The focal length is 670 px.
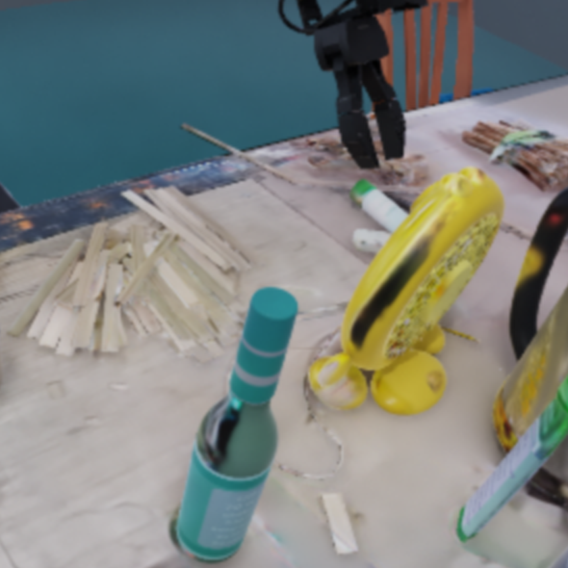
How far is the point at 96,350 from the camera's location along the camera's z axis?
59.0 cm

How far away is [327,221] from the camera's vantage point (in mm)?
842

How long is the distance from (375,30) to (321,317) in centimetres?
36.7

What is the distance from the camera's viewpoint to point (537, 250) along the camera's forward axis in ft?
1.965

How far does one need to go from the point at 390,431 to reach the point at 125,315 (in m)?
0.274

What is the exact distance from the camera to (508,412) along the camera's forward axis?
0.585m

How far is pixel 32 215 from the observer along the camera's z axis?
724 millimetres

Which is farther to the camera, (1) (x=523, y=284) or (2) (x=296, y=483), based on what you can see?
(1) (x=523, y=284)

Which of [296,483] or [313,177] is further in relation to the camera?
[313,177]

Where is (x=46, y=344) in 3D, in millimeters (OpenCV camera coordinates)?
(-214, 57, 575)

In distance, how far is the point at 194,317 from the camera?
646mm

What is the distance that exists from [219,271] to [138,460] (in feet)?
0.850

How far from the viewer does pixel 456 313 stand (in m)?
0.749

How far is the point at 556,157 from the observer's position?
41.20 inches

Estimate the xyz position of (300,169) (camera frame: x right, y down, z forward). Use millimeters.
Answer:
(25, -162, 934)

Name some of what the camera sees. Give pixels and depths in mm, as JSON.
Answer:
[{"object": "yellow desk fan", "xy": [431, 231], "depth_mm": 493}]

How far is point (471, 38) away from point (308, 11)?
34.72 inches

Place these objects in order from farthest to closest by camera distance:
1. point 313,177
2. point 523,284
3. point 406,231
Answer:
point 313,177
point 523,284
point 406,231
